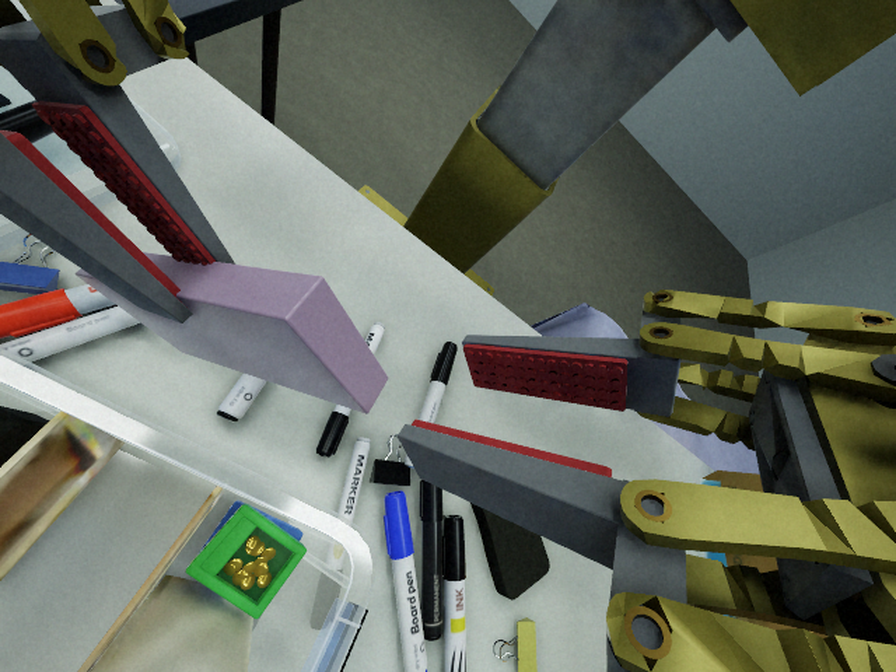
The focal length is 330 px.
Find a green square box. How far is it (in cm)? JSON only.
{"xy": [242, 567], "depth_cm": 21.0}
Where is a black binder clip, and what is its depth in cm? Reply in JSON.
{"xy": [392, 475], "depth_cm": 29.7}
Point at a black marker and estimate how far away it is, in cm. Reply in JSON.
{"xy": [433, 578], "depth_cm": 27.9}
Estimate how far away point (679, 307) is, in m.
0.105
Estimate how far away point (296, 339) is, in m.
0.097
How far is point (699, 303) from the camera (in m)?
0.105
